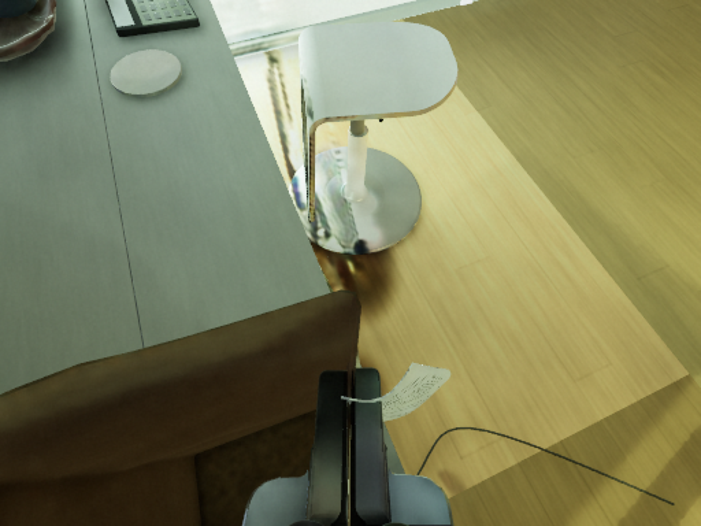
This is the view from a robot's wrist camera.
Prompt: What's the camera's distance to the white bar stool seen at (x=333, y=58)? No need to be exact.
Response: 1.1 m.

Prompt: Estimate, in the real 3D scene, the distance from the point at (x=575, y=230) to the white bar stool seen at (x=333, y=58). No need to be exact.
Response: 1.0 m.

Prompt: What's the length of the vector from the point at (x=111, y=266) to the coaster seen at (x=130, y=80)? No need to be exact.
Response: 0.4 m.

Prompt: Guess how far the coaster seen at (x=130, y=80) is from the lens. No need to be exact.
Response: 0.7 m.

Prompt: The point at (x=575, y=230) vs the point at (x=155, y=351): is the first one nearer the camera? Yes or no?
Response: No.

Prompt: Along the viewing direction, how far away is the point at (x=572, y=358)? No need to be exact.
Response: 1.3 m.

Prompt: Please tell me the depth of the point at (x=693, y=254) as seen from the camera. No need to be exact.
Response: 1.5 m.

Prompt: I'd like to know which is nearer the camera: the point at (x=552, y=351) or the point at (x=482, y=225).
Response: The point at (x=552, y=351).

